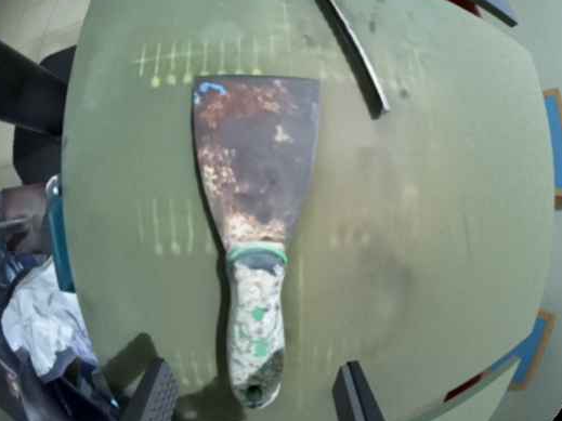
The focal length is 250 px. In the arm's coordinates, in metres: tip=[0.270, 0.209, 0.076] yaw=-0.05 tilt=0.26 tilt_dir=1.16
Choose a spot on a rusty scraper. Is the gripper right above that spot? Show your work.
Rusty scraper: at (257, 220)
Spot straight below the gripper: (252, 337)
Offset right in the image ~ 0.003 m
Offset up in the image ~ 0.058 m
Image right, in the arm's axes = (cos(yaw), sin(yaw)) = (cos(-0.05), sin(-0.05)) = (0.999, -0.050)
Image up, in the arm's axes = (-sin(yaw), cos(yaw)) = (0.050, 0.999)
Move = offset right * image right + offset up * image up = 0.003 * (0.999, -0.050) + 0.058 * (0.050, 0.999) = (0.006, 0.058) m
Target = tip + move = (0.270, 0.209) + (0.006, 0.058) = (0.276, 0.267) m
Distance to move = sqrt(0.006**2 + 0.058**2) = 0.058 m
Lined up (within 0.02 m)? 0.058 >= 0.02, so no
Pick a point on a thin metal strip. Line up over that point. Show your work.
Thin metal strip: at (367, 77)
Spot straight below the gripper: (252, 337)
Offset right in the image ~ 0.069 m
Offset up in the image ~ 0.142 m
Image right, in the arm's axes = (cos(yaw), sin(yaw)) = (cos(-0.05), sin(-0.05)) = (0.999, -0.050)
Image up, in the arm's axes = (-sin(yaw), cos(yaw)) = (0.050, 0.999)
Move = offset right * image right + offset up * image up = 0.069 * (0.999, -0.050) + 0.142 * (0.050, 0.999) = (0.076, 0.138) m
Target = tip + move = (0.270, 0.209) + (0.076, 0.138) = (0.346, 0.347) m
Distance to move = sqrt(0.076**2 + 0.138**2) = 0.158 m
Lined up before the move (within 0.02 m)? 0.158 >= 0.02, so no
